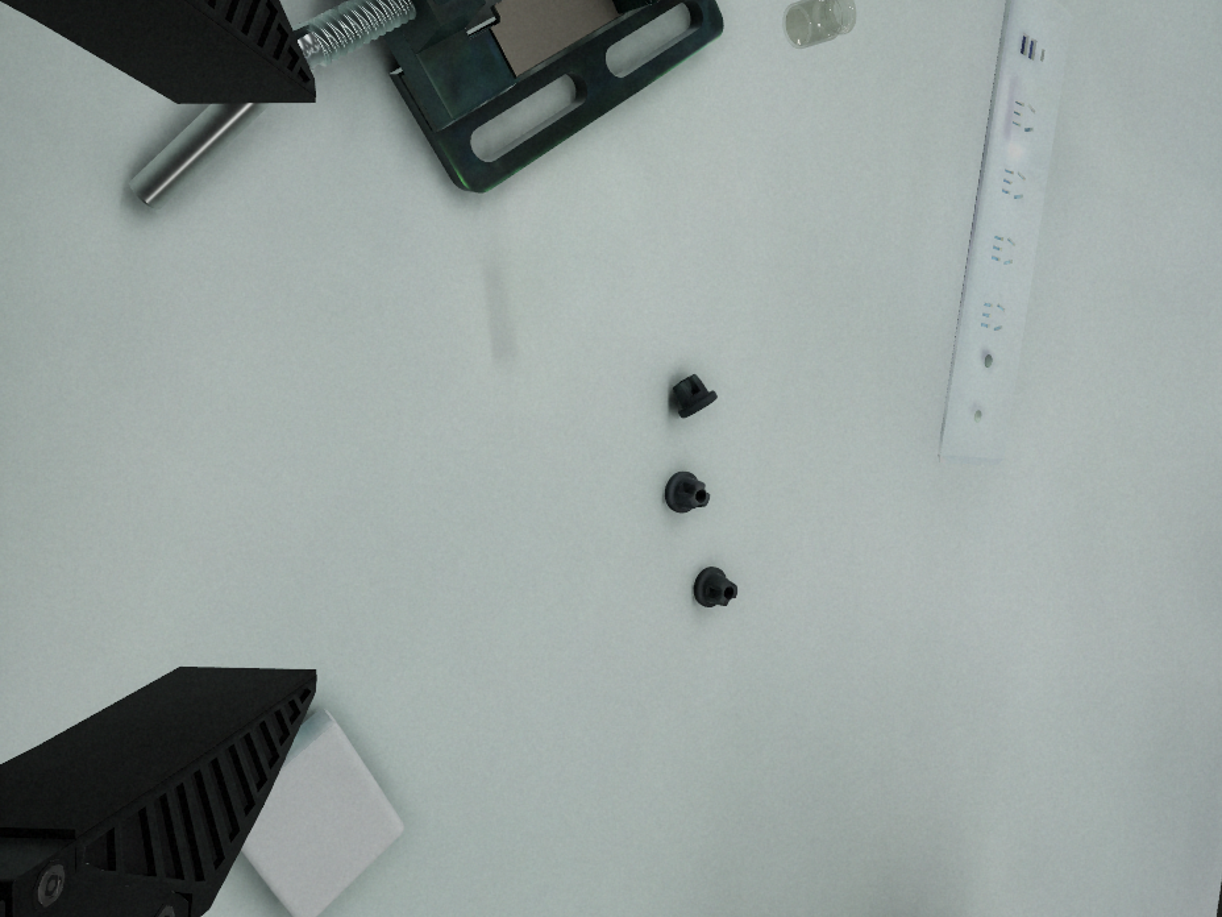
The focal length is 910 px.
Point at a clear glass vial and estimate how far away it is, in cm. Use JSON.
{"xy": [832, 15], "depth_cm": 42.2}
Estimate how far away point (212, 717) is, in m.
0.150
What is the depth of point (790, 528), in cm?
47.7
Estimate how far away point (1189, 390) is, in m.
0.784
